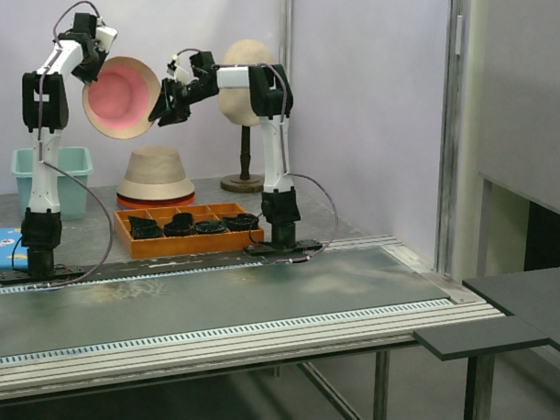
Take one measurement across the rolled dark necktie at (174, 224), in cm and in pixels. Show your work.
Actual span ≈ 8.5 cm
Edge pixels: (162, 225), (195, 223)
Span in the image = √((195 − 162)² + (225 − 223)²) = 33 px
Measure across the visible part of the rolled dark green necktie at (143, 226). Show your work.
Actual span ≈ 7.0 cm
Edge pixels: (131, 228), (158, 225)
Span in the image = √((158 − 131)² + (228 − 225)²) = 27 px
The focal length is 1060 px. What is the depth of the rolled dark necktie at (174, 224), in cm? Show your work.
Depth = focal length × actual span / span in the image = 1060 × 8.5 / 33 = 273.0 cm
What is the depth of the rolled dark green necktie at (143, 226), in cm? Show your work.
Depth = focal length × actual span / span in the image = 1060 × 7.0 / 27 = 274.8 cm
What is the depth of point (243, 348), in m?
2.182
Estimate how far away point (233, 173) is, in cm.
354.3
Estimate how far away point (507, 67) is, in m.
3.631
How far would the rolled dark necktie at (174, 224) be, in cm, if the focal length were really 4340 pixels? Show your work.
Depth = focal length × actual span / span in the image = 4340 × 8.5 / 33 = 1117.9 cm
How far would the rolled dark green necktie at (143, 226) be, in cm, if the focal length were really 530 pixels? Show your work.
Depth = focal length × actual span / span in the image = 530 × 7.0 / 27 = 137.4 cm
